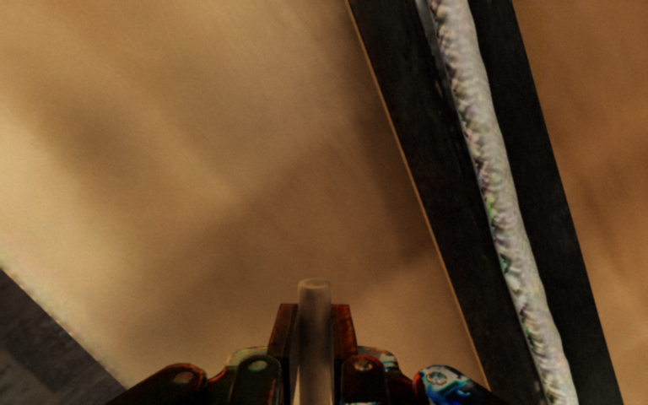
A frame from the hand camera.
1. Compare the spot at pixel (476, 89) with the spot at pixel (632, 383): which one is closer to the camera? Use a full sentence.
Of the spot at pixel (476, 89) and the spot at pixel (632, 383), the camera is closer to the spot at pixel (476, 89).
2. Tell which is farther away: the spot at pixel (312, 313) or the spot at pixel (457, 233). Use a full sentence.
Ranking the spot at pixel (312, 313) and the spot at pixel (457, 233) by depth, the farther comes out as the spot at pixel (457, 233).
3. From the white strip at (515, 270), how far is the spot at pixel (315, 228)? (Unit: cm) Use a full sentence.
As the crow flies, the white strip at (515, 270) to the spot at pixel (315, 228) is 11.4 cm.
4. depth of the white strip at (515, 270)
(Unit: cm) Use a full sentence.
The depth of the white strip at (515, 270) is 20.4 cm.
